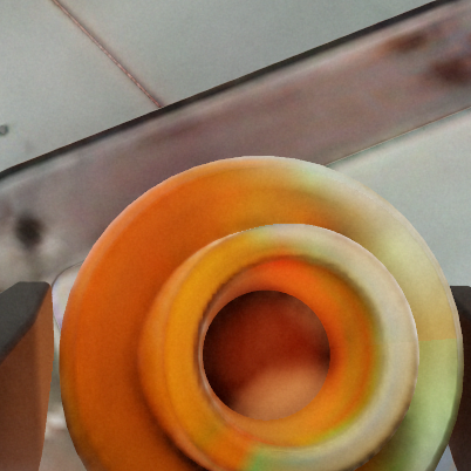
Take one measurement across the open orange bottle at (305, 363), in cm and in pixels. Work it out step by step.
Real span ≈ 3.9 cm
Edges: (58, 363), (463, 363)
Span in pixels = 463 - 58 = 405 px
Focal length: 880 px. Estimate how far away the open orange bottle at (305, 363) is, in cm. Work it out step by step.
Distance from the camera = focal length × real span / span in pixels = 880 × 3.9 / 405 = 8.5 cm
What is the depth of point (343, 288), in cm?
7.3
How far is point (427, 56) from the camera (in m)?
0.197
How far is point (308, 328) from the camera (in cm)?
8.4
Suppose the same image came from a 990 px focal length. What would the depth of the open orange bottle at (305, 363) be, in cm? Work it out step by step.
Distance from the camera = focal length × real span / span in pixels = 990 × 3.9 / 405 = 9.5 cm
